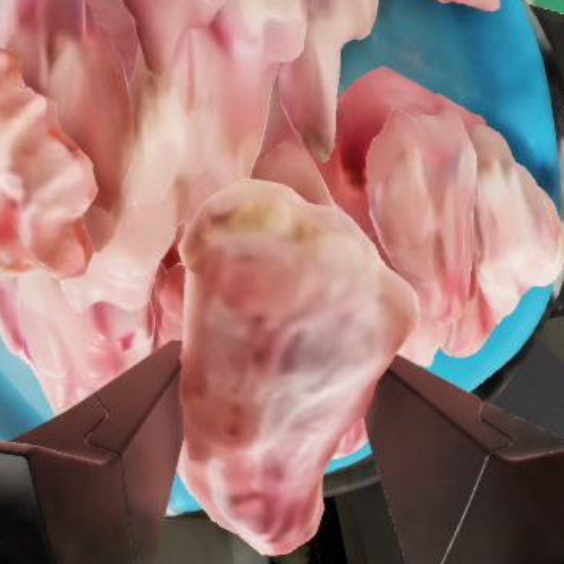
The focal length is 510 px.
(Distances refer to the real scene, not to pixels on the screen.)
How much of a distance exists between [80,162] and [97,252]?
0.080 ft

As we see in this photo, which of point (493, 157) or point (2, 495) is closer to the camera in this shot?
point (2, 495)

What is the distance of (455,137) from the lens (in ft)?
0.48

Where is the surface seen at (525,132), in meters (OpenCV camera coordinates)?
(0.085, -0.050, 0.157)

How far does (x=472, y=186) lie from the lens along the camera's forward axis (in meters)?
0.15

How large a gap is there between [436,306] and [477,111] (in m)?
0.07

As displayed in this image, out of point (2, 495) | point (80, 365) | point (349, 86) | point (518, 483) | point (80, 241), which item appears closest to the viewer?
point (2, 495)

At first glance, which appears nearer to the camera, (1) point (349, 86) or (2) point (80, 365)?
(2) point (80, 365)

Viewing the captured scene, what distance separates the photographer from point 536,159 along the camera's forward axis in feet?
0.52

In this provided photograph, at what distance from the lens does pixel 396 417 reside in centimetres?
9.0

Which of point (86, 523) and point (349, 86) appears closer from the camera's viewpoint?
point (86, 523)

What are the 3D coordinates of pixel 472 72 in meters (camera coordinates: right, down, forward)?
(0.065, -0.069, 0.153)

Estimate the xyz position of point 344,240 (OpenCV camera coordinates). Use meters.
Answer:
(0.010, -0.007, 0.080)

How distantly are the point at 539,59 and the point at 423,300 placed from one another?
9.3 cm

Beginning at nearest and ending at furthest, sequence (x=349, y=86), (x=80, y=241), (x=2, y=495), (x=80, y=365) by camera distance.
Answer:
(x=2, y=495), (x=80, y=241), (x=80, y=365), (x=349, y=86)

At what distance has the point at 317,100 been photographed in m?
0.13

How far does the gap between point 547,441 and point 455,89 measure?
12.6cm

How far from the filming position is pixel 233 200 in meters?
0.08

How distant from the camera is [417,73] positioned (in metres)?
0.15

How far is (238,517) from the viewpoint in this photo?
0.299 feet

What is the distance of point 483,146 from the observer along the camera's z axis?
5.98 inches

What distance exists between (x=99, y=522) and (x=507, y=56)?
0.17 meters

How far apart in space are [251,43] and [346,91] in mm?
41
